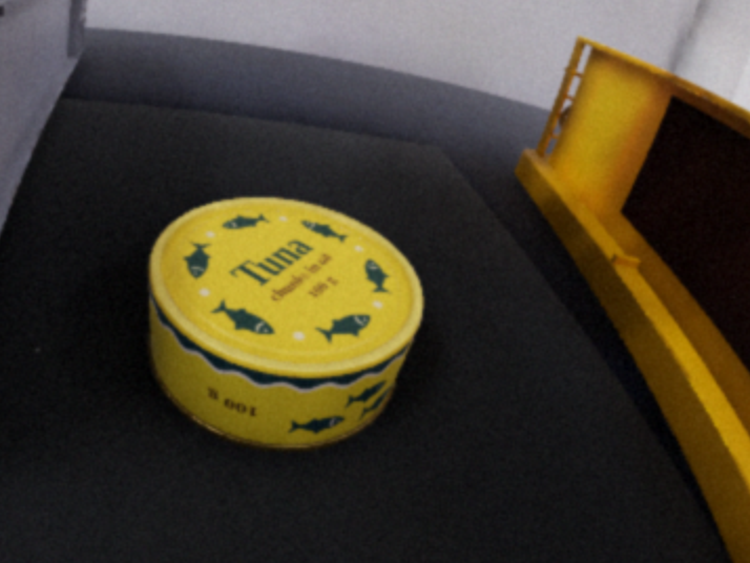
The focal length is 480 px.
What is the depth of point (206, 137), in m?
0.256
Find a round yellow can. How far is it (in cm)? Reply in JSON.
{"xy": [259, 366], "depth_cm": 9.1}
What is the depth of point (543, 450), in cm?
12.2
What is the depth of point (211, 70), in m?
0.387
